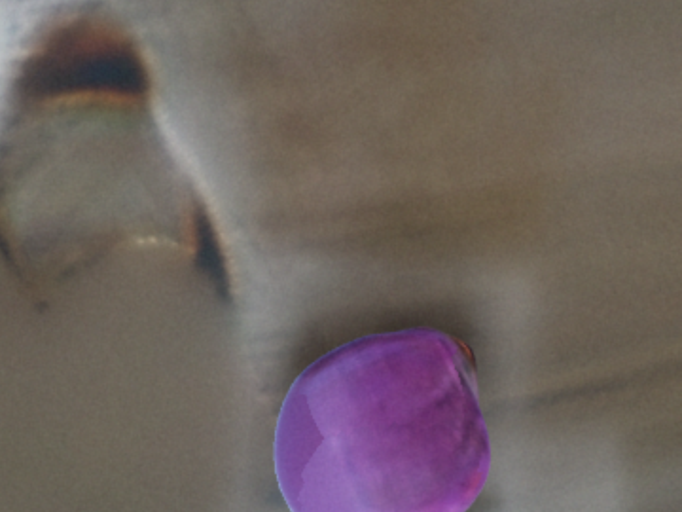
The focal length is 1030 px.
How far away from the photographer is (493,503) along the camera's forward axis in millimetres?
272

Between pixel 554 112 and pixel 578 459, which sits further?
pixel 578 459

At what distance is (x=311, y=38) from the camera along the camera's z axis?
0.226 metres

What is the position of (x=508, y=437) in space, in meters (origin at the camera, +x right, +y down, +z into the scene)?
(0.043, 0.047, 0.264)

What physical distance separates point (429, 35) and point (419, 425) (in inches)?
3.30

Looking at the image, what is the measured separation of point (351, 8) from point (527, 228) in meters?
0.065

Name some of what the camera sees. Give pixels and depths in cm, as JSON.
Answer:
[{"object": "purple toy vegetable", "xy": [402, 446], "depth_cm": 21.3}]

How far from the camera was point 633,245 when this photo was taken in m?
0.241

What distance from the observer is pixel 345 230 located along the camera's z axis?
0.243 m

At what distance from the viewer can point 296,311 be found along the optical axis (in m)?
0.252

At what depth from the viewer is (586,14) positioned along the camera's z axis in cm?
22.0

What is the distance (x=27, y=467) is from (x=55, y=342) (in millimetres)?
39

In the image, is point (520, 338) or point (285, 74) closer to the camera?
point (285, 74)

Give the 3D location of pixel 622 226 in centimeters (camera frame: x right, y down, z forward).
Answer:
(6.6, -0.7, 23.9)

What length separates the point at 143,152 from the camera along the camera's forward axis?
0.781ft

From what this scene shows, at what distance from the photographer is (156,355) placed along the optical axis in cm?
25.9

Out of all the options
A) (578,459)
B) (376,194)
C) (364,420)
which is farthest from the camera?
(578,459)

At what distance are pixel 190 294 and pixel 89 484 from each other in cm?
6.4
